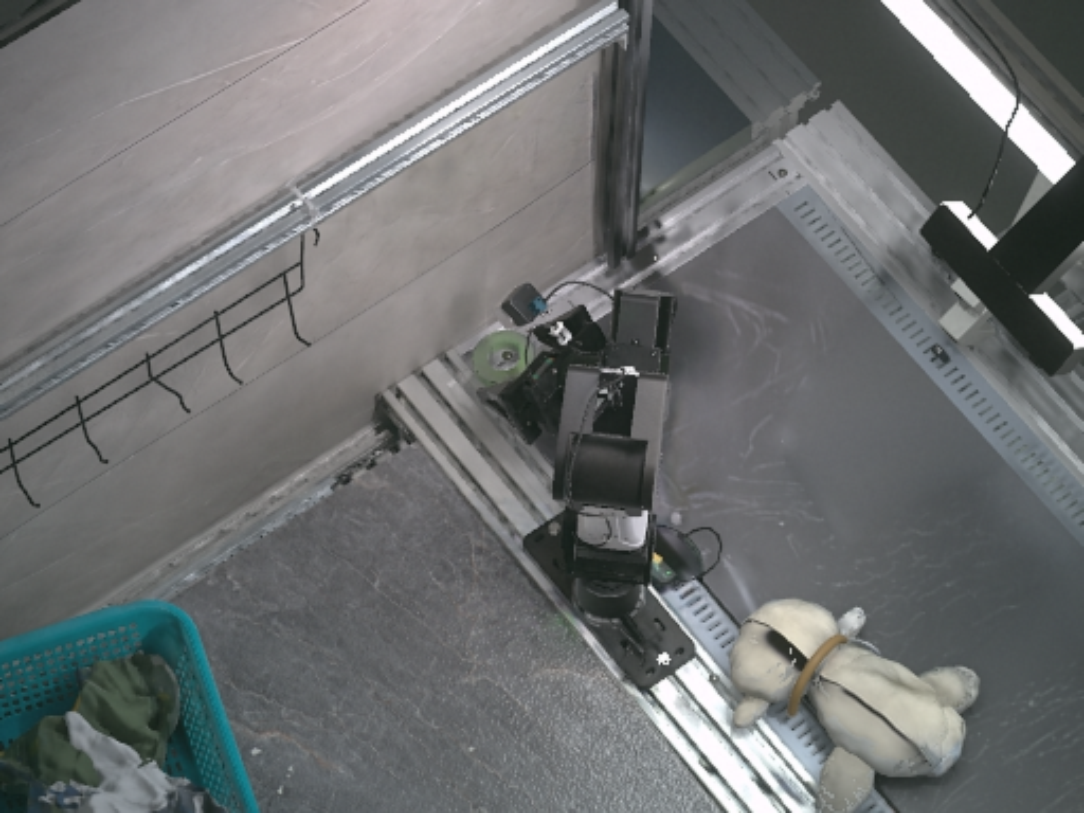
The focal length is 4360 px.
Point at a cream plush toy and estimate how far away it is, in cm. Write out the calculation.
Location: (850, 701)
Opposite edges: (730, 650), (948, 769)
Size in the image = sqrt((948 - 730)^2 + (769 - 650)^2) = 248 px
True size: about 23.6 cm
Distance from the camera = focal length * true size / size in the image = 4360 * 23.6 / 248 = 414.9 cm
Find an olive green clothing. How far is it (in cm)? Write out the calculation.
Location: (125, 714)
Opposite edges: (76, 700), (177, 715)
Size in the image = sqrt((177 - 76)^2 + (715 - 700)^2) = 102 px
True size: about 9.8 cm
Distance from the camera = focal length * true size / size in the image = 4360 * 9.8 / 102 = 418.9 cm
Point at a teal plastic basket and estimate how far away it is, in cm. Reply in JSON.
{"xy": [151, 629], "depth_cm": 416.8}
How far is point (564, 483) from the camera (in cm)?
390.2
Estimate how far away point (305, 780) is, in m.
4.178
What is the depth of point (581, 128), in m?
4.238
